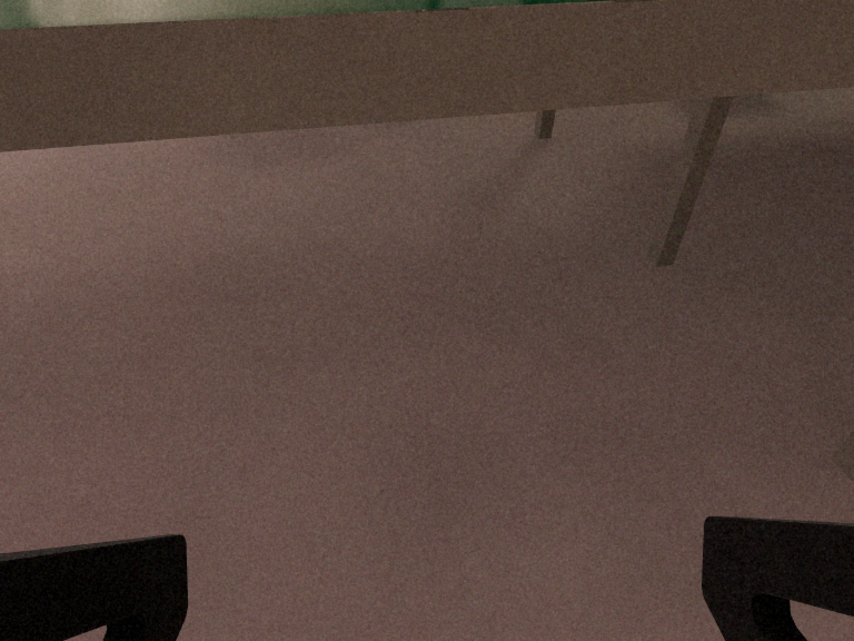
Quick one: lateral offset from the jaws to the spot at column 635, row 53 in cm? 5.6 right
alignment move for the spot at column 206, row 65 in cm? 5.8 left / 10.2 up
How much should the hand move in the plane at right angles to the fingers to point right at the spot at column 207, row 11 in cm? 5.7 left / 11.4 up
What advance is still needed to bring the fingertips level with the spot at column 206, row 65 in cm? Number only. 4.9
Up or down, in the image from the gripper's camera, to point the fingers at the spot at column 635, row 53? up
